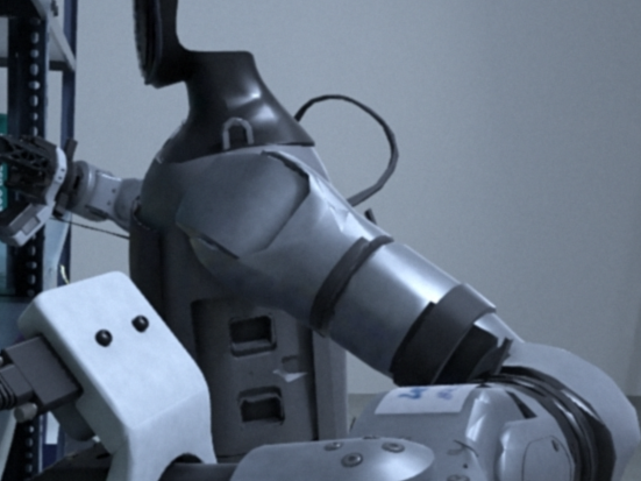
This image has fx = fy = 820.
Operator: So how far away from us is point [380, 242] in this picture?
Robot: 44.5 centimetres
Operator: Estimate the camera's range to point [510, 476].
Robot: 25.2 centimetres
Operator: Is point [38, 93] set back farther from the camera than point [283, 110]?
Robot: yes
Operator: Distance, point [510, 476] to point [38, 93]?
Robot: 89.7 centimetres
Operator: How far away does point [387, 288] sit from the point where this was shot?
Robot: 42.3 centimetres
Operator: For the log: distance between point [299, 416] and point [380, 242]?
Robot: 18.2 centimetres
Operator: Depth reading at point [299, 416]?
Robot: 57.2 centimetres
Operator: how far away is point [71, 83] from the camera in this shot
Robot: 210.5 centimetres
